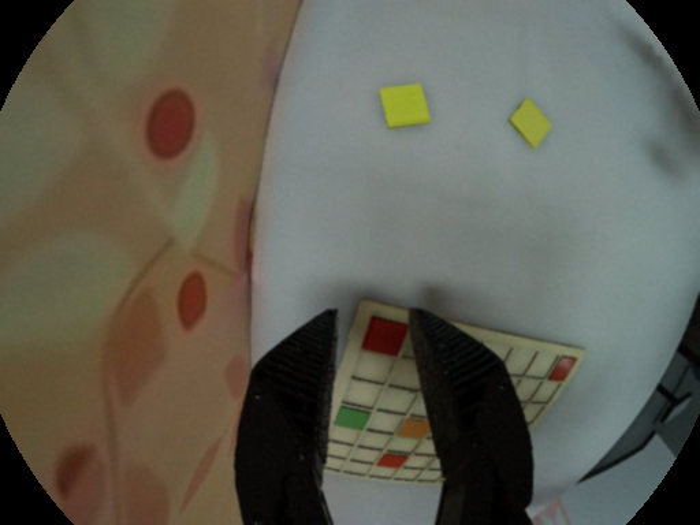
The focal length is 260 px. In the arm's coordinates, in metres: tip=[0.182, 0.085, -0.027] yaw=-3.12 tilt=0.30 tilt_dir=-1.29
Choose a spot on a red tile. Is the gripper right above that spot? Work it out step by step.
Red tile: at (386, 342)
Spot straight below the gripper: (373, 284)
Offset right in the image ≈ 0.009 m
Offset up in the image ≈ -0.039 m
Image right, in the arm's axes = (cos(yaw), sin(yaw)) = (cos(-3.12), sin(-3.12)) = (-1.000, -0.022)
Image up, in the arm's axes = (-sin(yaw), cos(yaw)) = (0.022, -1.000)
Move = offset right × image right + offset up × image up = 0.009 × (-1.000, -0.022) + (-0.039) × (0.022, -1.000) = (-0.010, 0.039) m
New position = tip + move = (0.182, 0.085) + (-0.010, 0.039) = (0.172, 0.124) m
Length of the move = √((-0.010)² + 0.039²) = 0.040 m
Lined up (within 0.02 m)? 0.040 ≥ 0.02, so no
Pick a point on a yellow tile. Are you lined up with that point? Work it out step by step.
Yellow tile: at (535, 127)
Spot straight below the gripper: (373, 284)
Offset right in the image ≈ 0.105 m
Offset up in the image ≈ 0.108 m
Image right, in the arm's axes = (cos(yaw), sin(yaw)) = (cos(-3.12), sin(-3.12)) = (-1.000, -0.022)
Image up, in the arm's axes = (-sin(yaw), cos(yaw)) = (0.022, -1.000)
Move = offset right × image right + offset up × image up = 0.105 × (-1.000, -0.022) + 0.108 × (0.022, -1.000) = (-0.103, -0.110) m
New position = tip + move = (0.182, 0.085) + (-0.103, -0.110) = (0.079, -0.025) m
Length of the move = √((-0.103)² + (-0.110)²) = 0.151 m
Lined up (within 0.02 m)? 0.151 ≥ 0.02, so no
